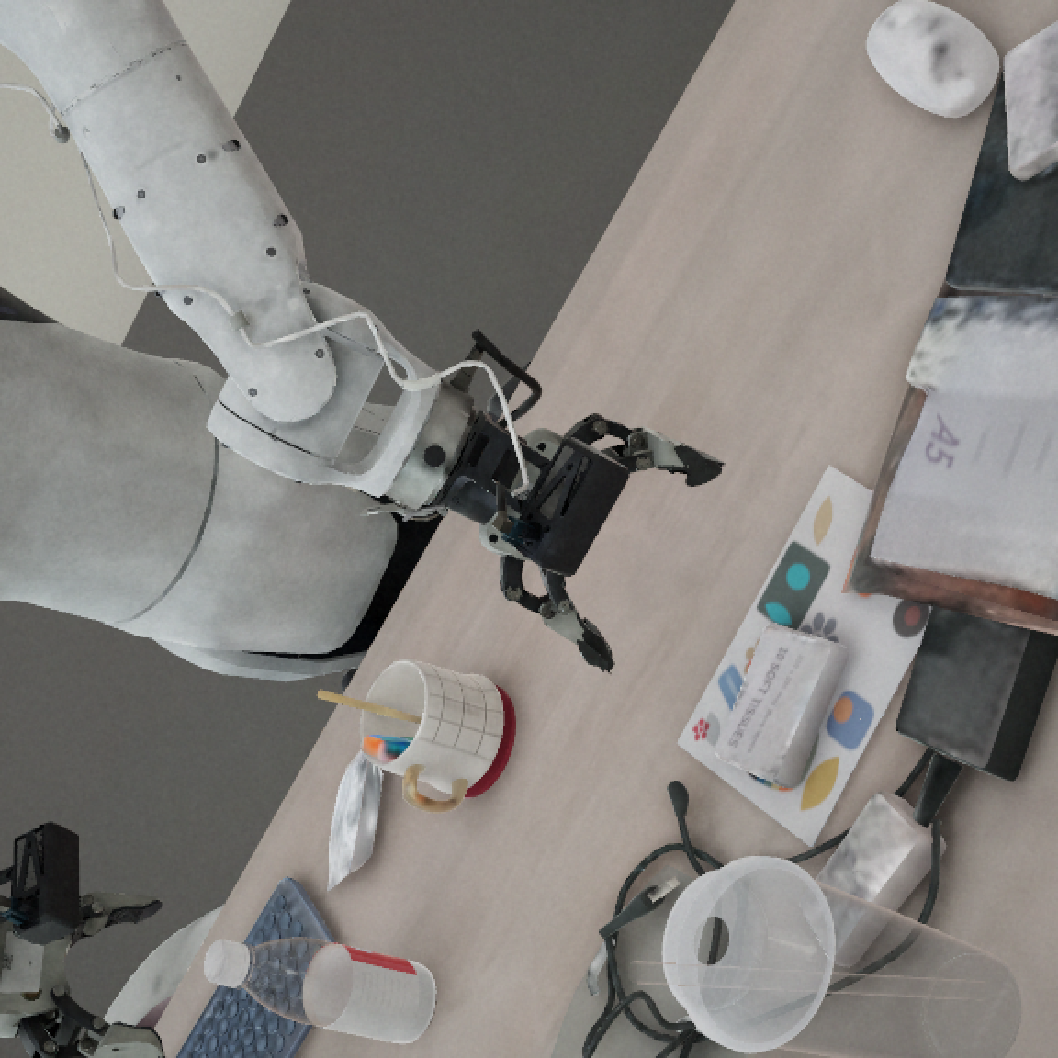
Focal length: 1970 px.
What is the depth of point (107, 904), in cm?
132.4
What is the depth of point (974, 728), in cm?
107.3
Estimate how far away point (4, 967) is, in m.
1.265
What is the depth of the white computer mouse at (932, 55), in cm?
121.4
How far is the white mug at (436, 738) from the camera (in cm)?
148.1
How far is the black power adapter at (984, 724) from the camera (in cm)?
112.6
